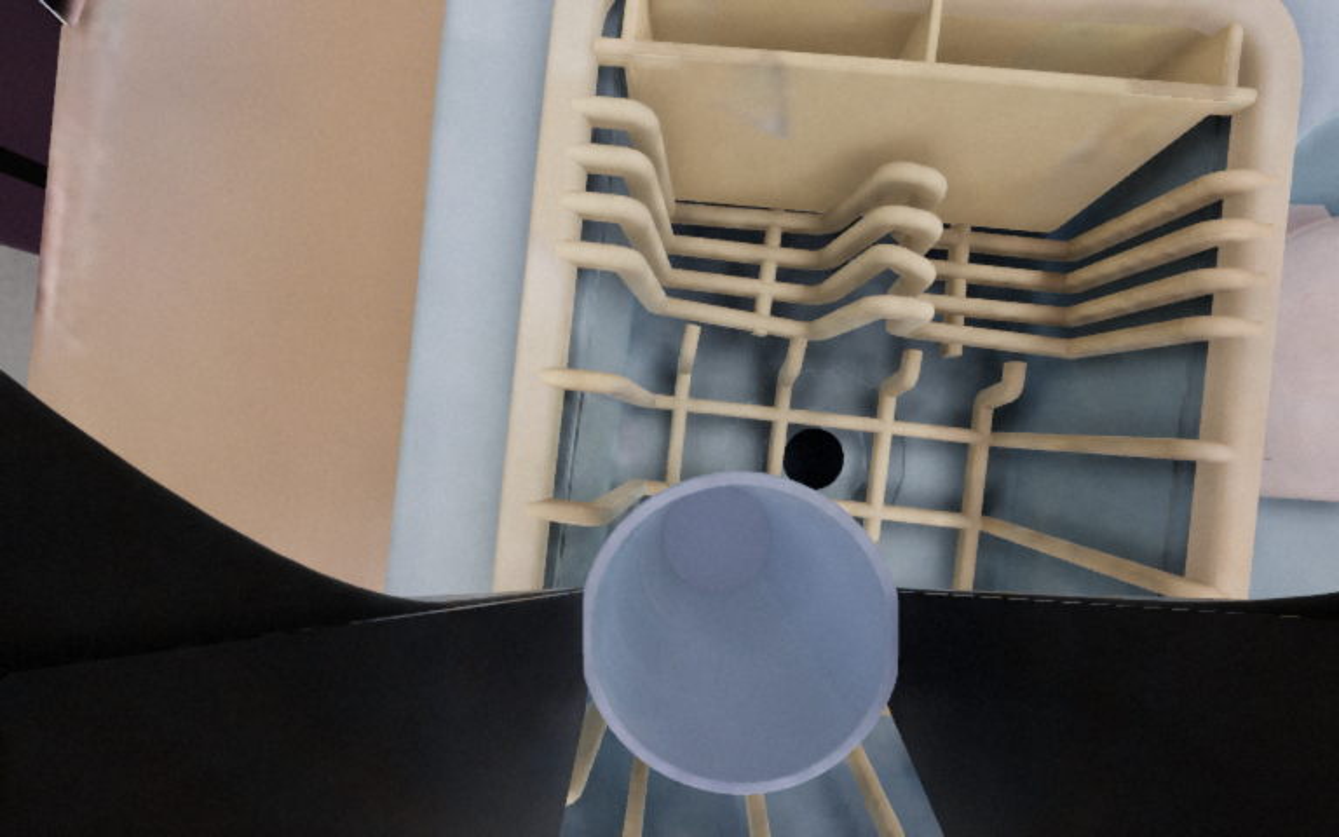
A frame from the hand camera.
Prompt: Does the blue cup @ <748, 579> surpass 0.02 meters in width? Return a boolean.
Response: True

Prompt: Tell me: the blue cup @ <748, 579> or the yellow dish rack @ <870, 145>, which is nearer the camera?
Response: The yellow dish rack.

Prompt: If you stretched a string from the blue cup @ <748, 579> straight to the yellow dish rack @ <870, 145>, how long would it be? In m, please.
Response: Approximately 0.106 meters.

